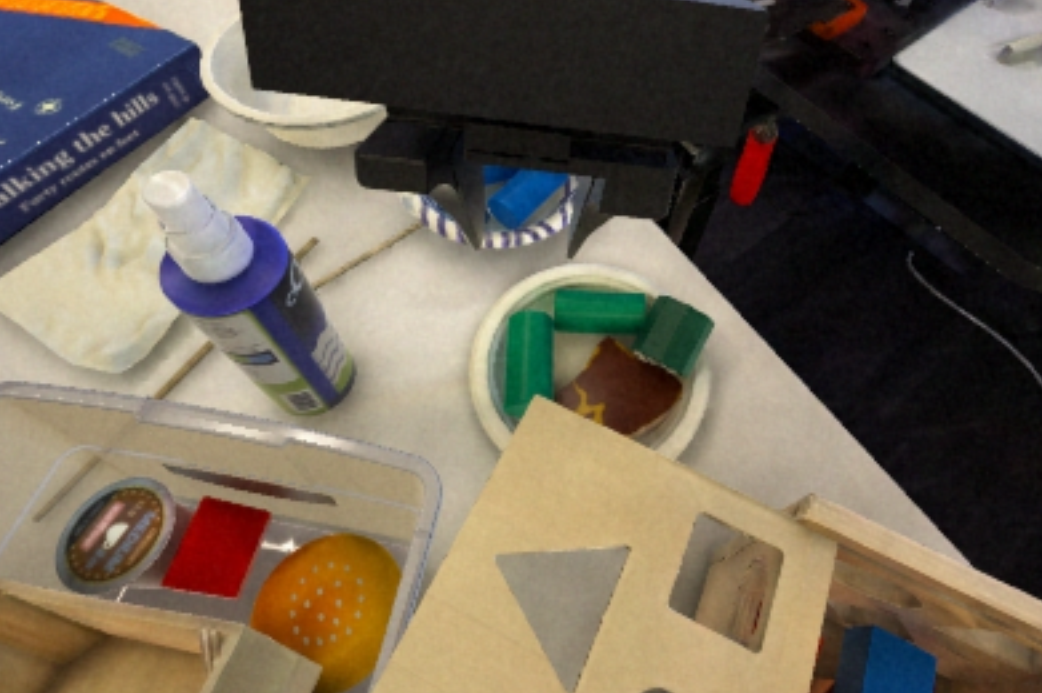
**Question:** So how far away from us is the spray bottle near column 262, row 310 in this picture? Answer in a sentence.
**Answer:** The spray bottle near column 262, row 310 sits 265mm from the camera.

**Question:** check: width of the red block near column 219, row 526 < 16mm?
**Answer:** No

